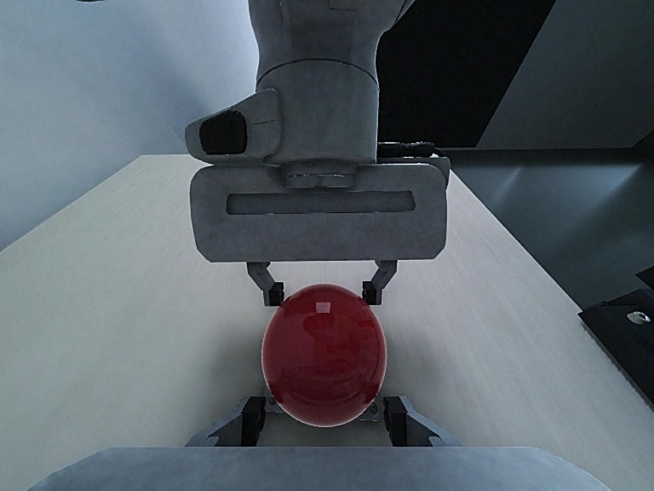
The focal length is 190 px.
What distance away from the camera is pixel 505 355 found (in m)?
0.170

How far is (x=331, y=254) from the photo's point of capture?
15.2cm

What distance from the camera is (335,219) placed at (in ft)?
0.478

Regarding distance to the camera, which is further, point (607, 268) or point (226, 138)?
point (607, 268)

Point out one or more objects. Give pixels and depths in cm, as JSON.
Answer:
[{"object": "red button", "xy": [326, 369], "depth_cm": 10.5}]

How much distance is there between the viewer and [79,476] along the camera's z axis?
68 mm

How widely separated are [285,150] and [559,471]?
0.184 meters

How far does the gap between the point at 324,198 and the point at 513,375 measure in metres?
0.216

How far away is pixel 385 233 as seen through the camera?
148mm

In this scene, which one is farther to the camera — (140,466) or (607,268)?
(607,268)

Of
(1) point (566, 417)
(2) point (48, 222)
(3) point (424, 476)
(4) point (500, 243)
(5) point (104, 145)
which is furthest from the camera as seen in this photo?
(5) point (104, 145)

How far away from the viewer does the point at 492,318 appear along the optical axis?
0.192 meters

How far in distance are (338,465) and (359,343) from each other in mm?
51

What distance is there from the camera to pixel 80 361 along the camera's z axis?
0.169 m

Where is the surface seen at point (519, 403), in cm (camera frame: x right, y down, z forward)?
(15.0, 12.3, 14.8)

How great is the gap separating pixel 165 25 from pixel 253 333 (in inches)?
34.24

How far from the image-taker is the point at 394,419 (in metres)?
0.110

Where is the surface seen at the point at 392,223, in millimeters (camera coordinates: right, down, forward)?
(51, -17, 146)
